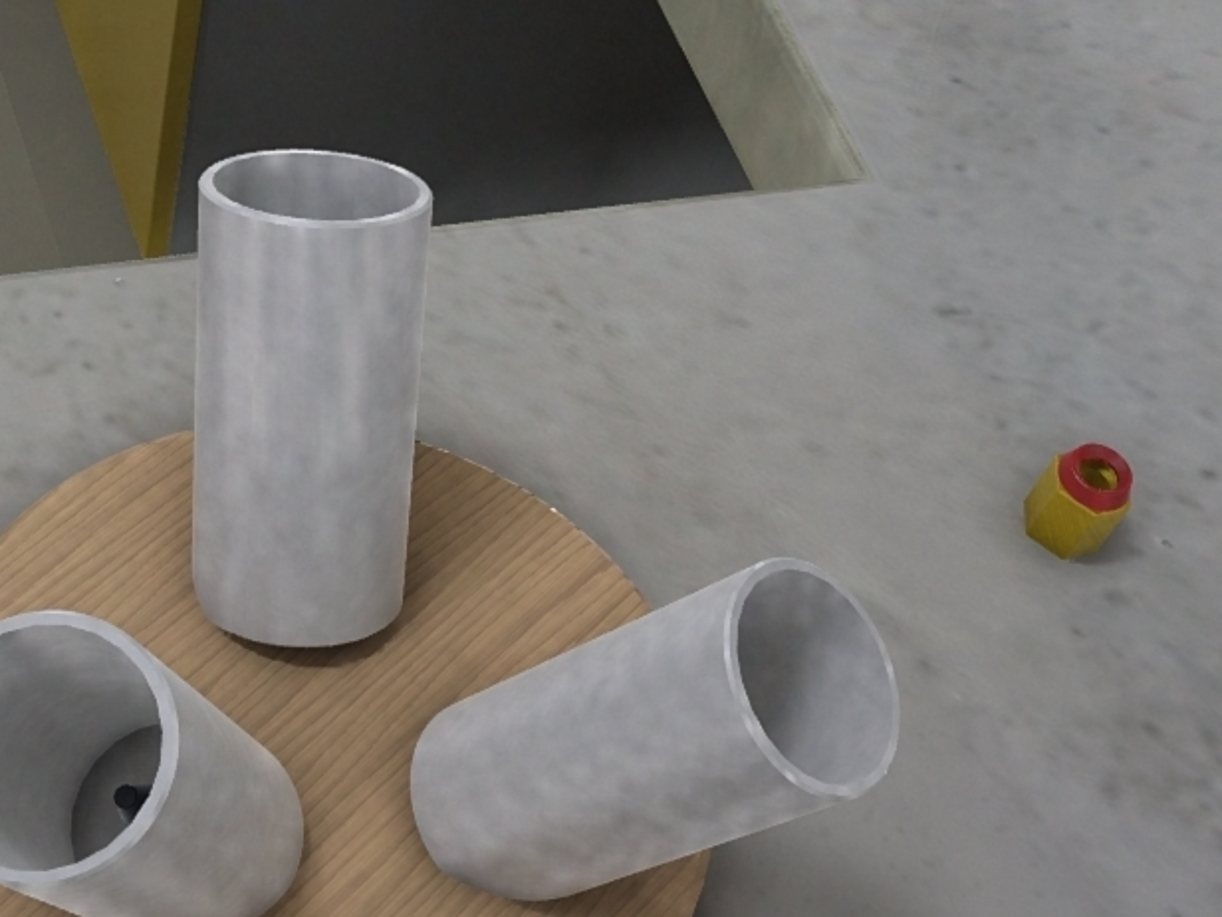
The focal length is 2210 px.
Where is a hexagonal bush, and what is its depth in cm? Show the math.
Position in the image: (1072, 521)
Edges: (1045, 547), (1114, 450)
Apparent size = sqrt((1114 - 1045)^2 + (547 - 450)^2) = 119 px
Real size: about 3.2 cm
Distance from the camera = focal length * real size / apparent size = 2210 * 3.2 / 119 = 59.4 cm
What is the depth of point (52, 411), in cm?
57.4
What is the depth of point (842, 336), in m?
0.649
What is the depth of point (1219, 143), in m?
0.732
